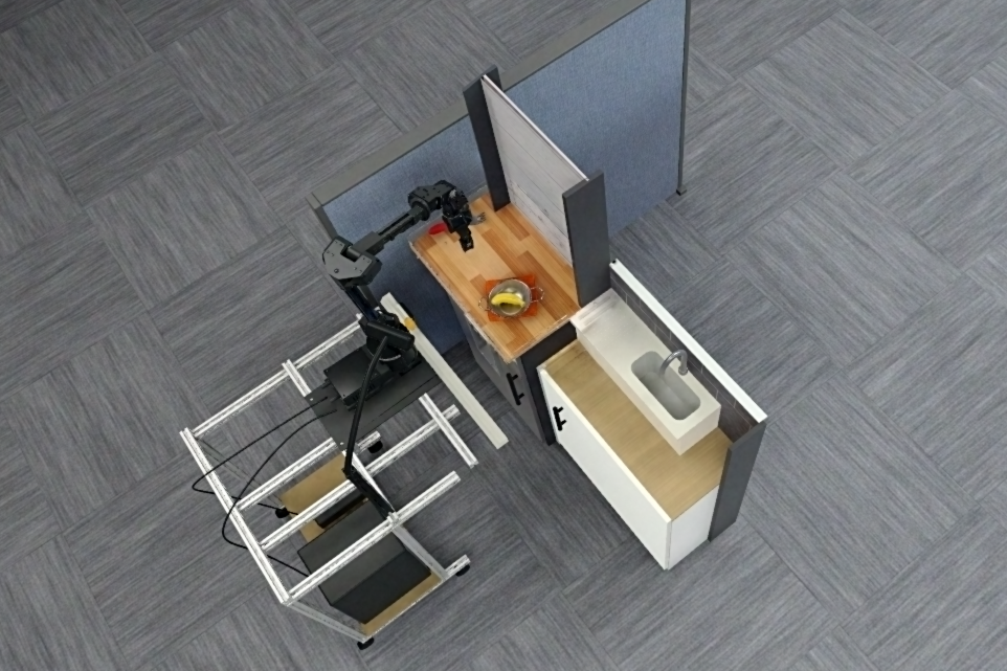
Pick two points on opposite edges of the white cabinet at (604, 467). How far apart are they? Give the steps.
Actual span ≈ 46.5 cm
Edges: (546, 396), (669, 546)
Span in the image = √((669 − 546)² + (546 − 396)²) = 194 px
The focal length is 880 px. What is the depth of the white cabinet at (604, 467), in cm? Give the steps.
Depth = focal length × actual span / span in the image = 880 × 46.5 / 194 = 210.9 cm
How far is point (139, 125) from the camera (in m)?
3.08
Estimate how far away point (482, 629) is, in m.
2.25
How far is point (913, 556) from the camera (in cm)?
225.6
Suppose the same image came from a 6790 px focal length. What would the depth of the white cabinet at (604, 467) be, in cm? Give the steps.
Depth = focal length × actual span / span in the image = 6790 × 46.5 / 194 = 1627.5 cm
